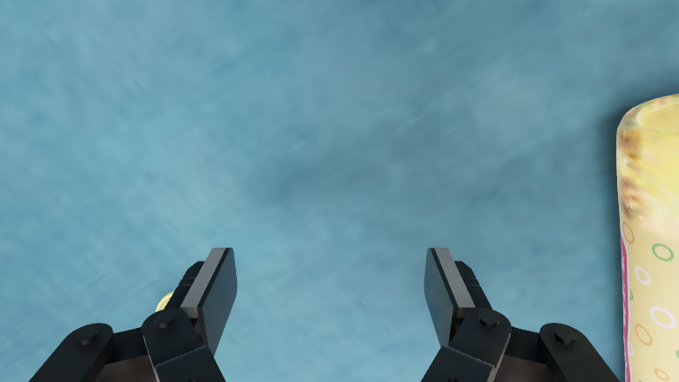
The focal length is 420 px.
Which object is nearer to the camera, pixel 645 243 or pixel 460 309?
pixel 460 309

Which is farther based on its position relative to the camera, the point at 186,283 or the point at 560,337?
the point at 186,283

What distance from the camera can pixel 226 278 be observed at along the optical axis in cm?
14.9

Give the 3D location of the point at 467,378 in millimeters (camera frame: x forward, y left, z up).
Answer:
(91, -28, -41)

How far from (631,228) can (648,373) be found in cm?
7.7

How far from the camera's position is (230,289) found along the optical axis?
15.4cm

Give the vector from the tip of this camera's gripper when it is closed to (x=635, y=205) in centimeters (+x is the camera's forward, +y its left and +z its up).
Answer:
(1.0, -12.6, 2.3)

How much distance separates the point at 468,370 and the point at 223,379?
0.178 feet

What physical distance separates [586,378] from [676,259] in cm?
10.3

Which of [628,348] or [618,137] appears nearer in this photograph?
[618,137]

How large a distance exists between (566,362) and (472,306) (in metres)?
0.028

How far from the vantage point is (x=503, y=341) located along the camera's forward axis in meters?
0.108

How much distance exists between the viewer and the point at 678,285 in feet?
0.555

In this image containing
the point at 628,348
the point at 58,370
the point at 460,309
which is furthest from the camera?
the point at 628,348

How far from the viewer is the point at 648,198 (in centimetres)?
16.5

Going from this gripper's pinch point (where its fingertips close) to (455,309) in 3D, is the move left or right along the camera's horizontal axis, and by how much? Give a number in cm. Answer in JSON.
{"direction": "right", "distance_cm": 3.8}

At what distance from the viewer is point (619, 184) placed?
18.1cm

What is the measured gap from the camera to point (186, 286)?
14.0 centimetres

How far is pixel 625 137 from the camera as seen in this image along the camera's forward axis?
6.64 inches

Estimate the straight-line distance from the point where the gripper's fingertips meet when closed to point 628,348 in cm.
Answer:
16.6

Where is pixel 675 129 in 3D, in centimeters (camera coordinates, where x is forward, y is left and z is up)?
(16.0, -12.9, 2.3)

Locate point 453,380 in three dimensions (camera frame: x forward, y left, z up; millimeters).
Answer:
(92, -25, -42)

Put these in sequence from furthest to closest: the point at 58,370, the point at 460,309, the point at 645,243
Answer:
the point at 645,243, the point at 460,309, the point at 58,370

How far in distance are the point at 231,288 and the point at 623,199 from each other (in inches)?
6.60

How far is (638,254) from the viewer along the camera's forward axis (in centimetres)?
18.1

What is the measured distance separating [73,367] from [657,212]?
20.2 centimetres

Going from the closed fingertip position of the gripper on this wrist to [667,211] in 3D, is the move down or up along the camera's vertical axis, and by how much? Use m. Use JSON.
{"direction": "up", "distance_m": 0.021}
